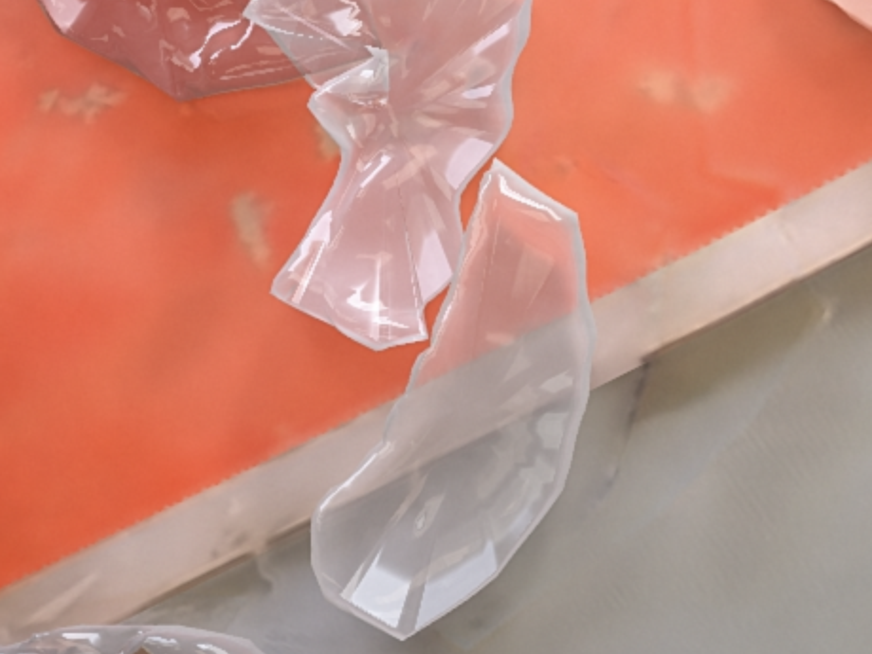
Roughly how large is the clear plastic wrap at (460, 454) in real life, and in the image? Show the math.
Physical size ≈ 20.2 cm
Edges: (374, 627), (577, 222)
Size in pixels = √((577 − 374)² + (627 − 222)²) = 453 px
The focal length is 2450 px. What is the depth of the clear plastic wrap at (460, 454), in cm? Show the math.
Depth = focal length × physical size / size in pixels = 2450 × 20.2 / 453 = 109.2 cm
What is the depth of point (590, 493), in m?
1.090
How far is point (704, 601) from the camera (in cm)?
106.5
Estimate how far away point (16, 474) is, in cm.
111.0
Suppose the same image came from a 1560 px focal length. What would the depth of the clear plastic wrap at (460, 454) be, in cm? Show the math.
Depth = focal length × physical size / size in pixels = 1560 × 20.2 / 453 = 69.6 cm
